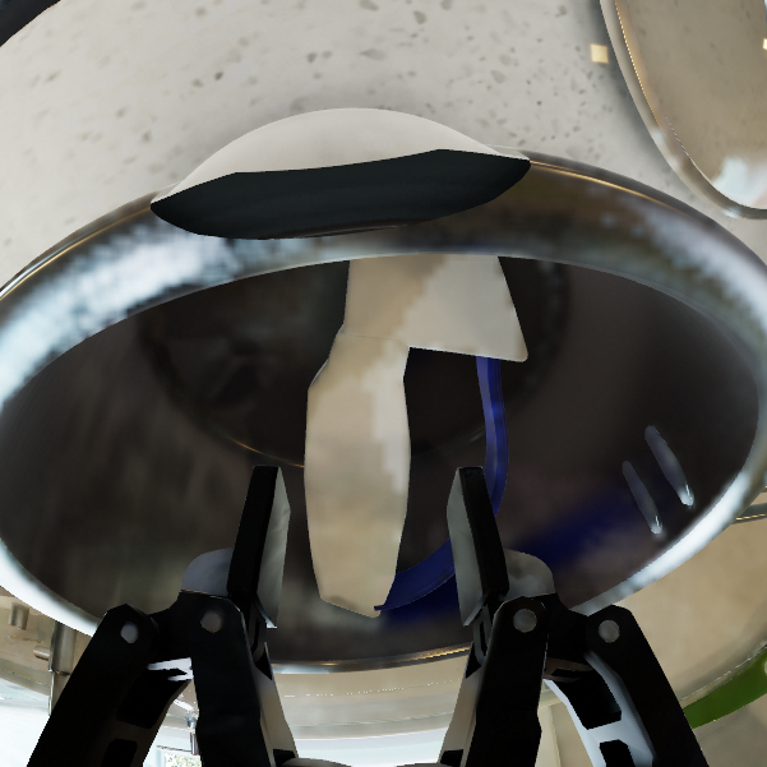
[INFO] end effector tip to the surface at x=506, y=68 distance: 127 millimeters
[INFO] lateral correction for the white utensil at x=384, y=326: 4 millimeters to the right
[INFO] distance from fingertips to the surface at x=668, y=125: 147 millimeters
[INFO] the white utensil approach depth from the gripper tips: 19 millimeters
[INFO] remaining stroke from fingertips to the surface at x=189, y=379: 49 millimeters
[INFO] TCP lateral offset to the surface at x=189, y=379: 70 millimeters to the left
